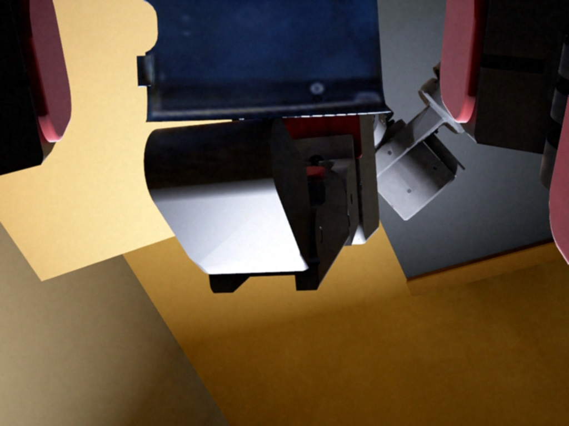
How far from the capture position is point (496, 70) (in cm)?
12.9

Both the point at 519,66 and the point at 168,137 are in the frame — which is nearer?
the point at 519,66

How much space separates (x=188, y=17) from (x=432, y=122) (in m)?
0.432

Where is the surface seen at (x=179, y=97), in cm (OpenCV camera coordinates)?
(-3.0, -3.3, 17.4)

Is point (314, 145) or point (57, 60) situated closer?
point (57, 60)

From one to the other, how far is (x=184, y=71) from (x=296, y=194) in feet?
0.168

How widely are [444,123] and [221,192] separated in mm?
462

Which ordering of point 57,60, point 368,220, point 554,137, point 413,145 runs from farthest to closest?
point 413,145 → point 368,220 → point 57,60 → point 554,137

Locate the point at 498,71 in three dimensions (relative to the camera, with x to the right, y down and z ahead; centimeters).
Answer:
(4.6, -3.0, 12.9)

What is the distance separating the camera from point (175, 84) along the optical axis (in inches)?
6.86

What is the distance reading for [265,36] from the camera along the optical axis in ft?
0.581

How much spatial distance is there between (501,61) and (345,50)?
56 mm

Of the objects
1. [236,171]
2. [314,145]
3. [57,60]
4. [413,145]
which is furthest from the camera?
[413,145]

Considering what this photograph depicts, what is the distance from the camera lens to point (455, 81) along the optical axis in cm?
14.4

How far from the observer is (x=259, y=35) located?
0.177 meters

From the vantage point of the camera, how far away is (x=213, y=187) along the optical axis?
6.68 inches

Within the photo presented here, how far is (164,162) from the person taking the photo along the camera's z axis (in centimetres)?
17.1

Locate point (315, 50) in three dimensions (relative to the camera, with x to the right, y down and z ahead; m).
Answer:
(0.009, -0.048, 0.178)

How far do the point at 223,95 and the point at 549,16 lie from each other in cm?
9.0

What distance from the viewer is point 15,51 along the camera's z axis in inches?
4.79

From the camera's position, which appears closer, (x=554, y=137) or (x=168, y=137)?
(x=554, y=137)

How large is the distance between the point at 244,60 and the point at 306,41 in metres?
0.019

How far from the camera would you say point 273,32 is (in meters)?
0.177
